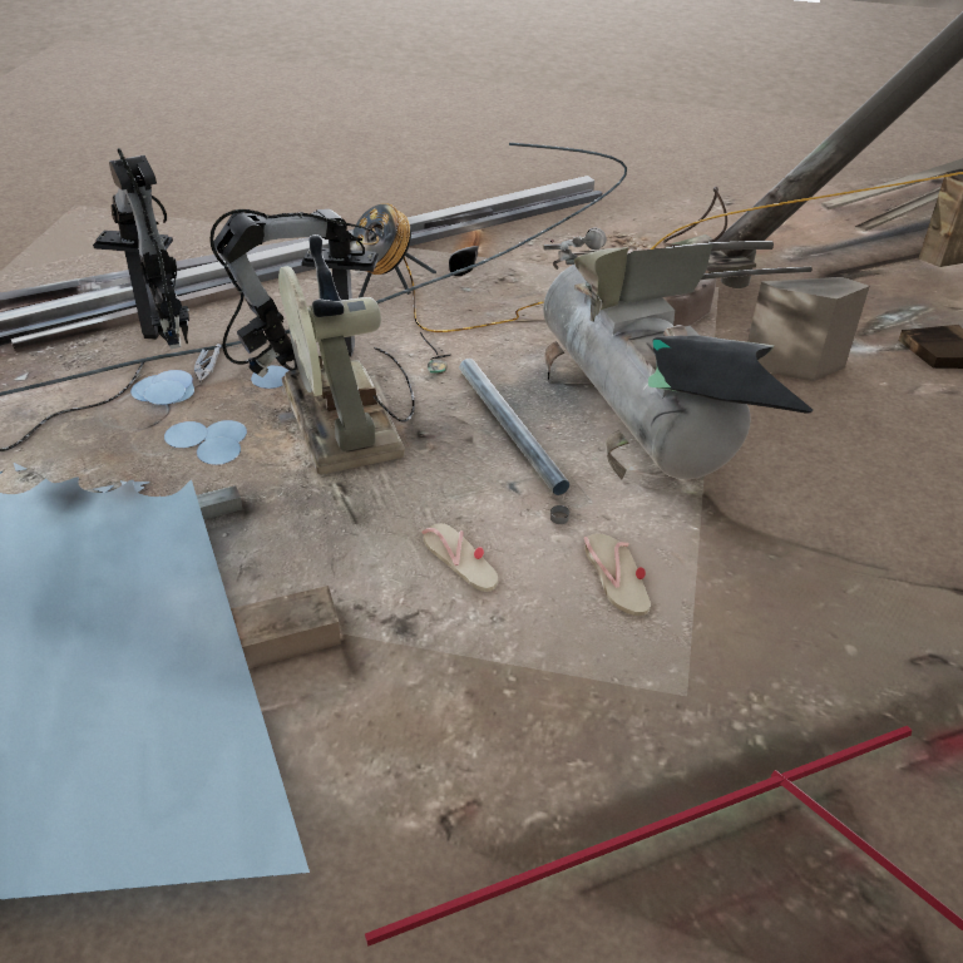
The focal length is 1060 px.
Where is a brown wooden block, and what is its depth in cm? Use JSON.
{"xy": [287, 622], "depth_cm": 234.7}
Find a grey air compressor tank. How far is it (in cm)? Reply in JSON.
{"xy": [591, 324], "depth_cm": 295.3}
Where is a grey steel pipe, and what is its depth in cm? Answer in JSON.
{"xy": [477, 378], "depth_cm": 312.8}
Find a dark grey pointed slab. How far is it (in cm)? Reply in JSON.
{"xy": [710, 364], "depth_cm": 261.5}
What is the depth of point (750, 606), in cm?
252.8
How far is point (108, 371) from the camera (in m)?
3.18
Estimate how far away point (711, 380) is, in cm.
259.2
